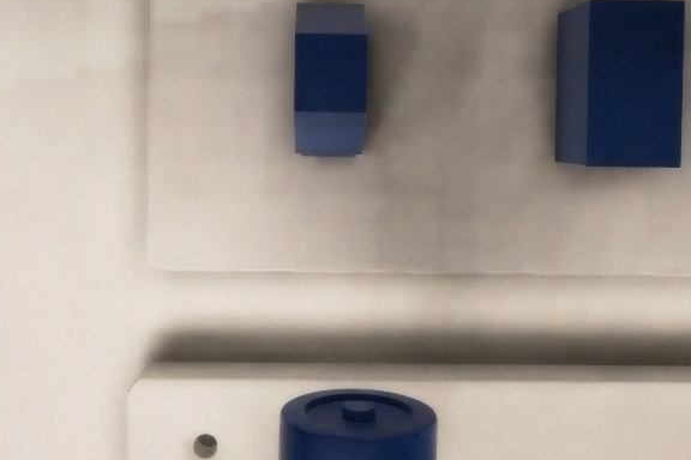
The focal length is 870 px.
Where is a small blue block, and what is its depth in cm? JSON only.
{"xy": [338, 92], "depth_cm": 10.5}
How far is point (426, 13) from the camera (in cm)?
12.0
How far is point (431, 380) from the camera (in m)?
0.122
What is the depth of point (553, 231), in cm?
12.2
